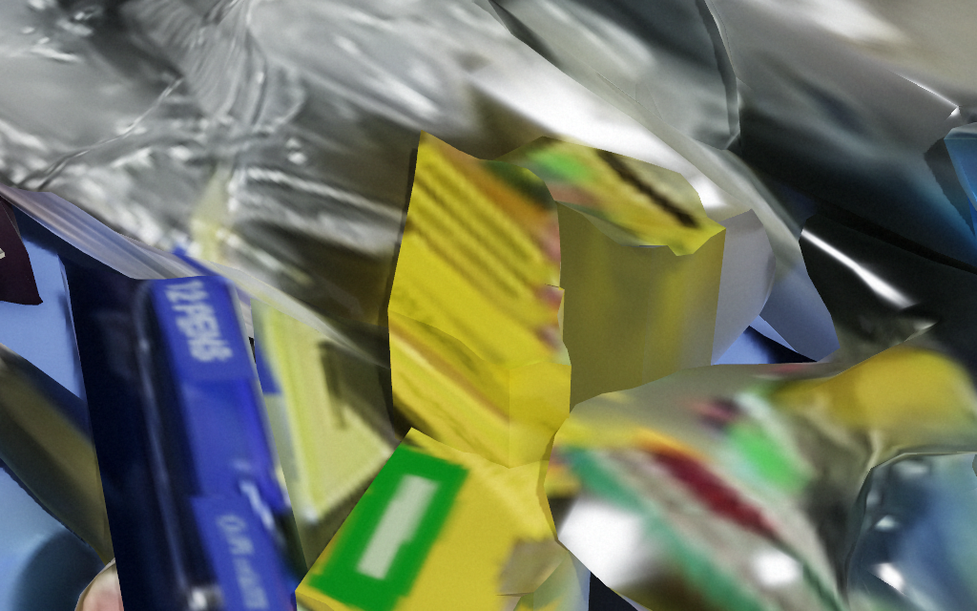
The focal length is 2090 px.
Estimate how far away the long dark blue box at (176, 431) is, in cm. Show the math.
Physical size ≈ 5.6 cm
Edge pixels: (95, 447), (268, 415)
Size in pixels = √((268 - 95)² + (447 - 415)²) = 176 px
Distance = focal length · physical size / size in pixels = 2090 · 5.6 / 176 = 66.5 cm
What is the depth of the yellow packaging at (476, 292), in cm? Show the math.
Physical size ≈ 9.4 cm
Edge pixels: (469, 154), (485, 459)
Size in pixels = √((485 - 469)² + (459 - 154)²) = 305 px
Distance = focal length · physical size / size in pixels = 2090 · 9.4 / 305 = 64.4 cm
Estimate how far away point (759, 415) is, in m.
0.630
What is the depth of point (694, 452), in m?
0.616
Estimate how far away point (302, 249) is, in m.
0.673
